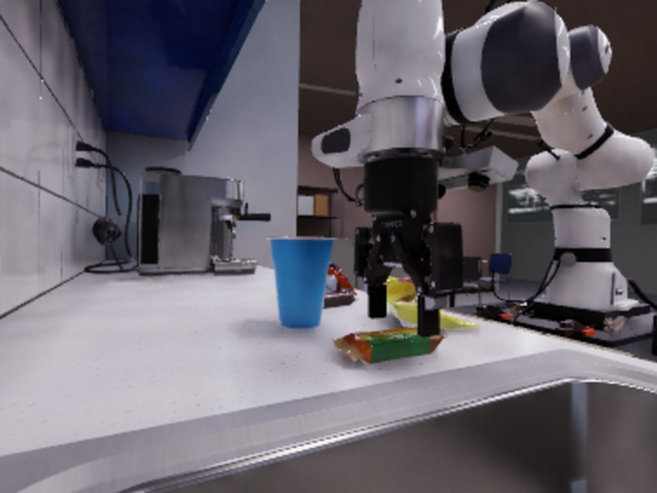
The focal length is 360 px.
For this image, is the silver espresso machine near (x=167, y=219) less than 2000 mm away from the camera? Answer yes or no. Yes.
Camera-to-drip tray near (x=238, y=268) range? 1098 mm.
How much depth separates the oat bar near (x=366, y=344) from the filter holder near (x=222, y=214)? 795 mm.
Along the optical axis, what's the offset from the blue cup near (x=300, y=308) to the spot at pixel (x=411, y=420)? -221 mm.
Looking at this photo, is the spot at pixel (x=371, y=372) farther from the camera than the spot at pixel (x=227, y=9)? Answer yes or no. No.
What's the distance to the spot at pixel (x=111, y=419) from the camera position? 228 mm.
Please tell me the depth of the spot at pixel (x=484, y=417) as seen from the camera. 273 mm.
